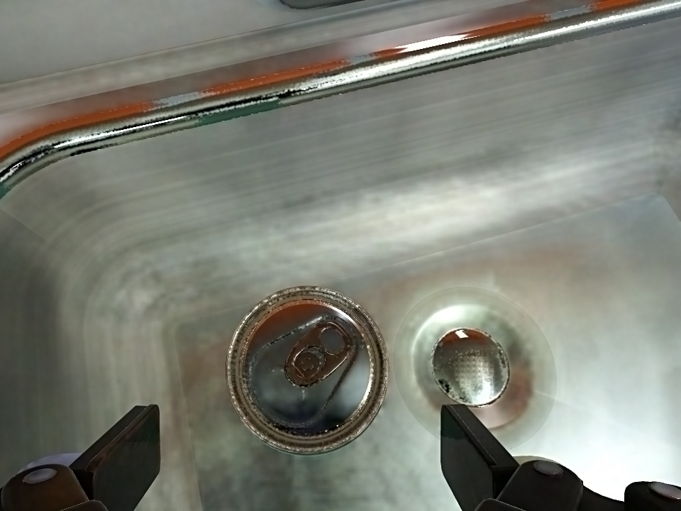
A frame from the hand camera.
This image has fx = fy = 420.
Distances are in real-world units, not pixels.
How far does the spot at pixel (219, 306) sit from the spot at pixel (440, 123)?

0.158m

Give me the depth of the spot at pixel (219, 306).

0.247m

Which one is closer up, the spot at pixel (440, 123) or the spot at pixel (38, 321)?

The spot at pixel (38, 321)

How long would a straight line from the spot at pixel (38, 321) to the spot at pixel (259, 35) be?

0.158m

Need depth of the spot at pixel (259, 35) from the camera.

0.173m

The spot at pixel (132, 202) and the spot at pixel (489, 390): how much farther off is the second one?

0.050m

